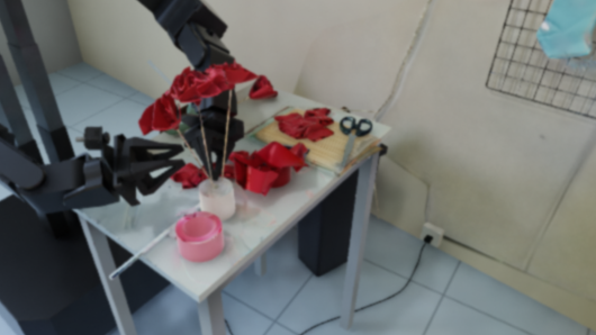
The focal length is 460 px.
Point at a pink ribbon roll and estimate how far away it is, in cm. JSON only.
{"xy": [213, 229], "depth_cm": 72.3}
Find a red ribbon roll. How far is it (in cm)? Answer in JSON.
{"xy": [261, 164], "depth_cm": 86.0}
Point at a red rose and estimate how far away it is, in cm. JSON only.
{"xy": [166, 115], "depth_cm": 66.3}
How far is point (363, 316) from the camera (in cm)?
147.9
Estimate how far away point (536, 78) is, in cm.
120.9
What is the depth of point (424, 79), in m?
1.438
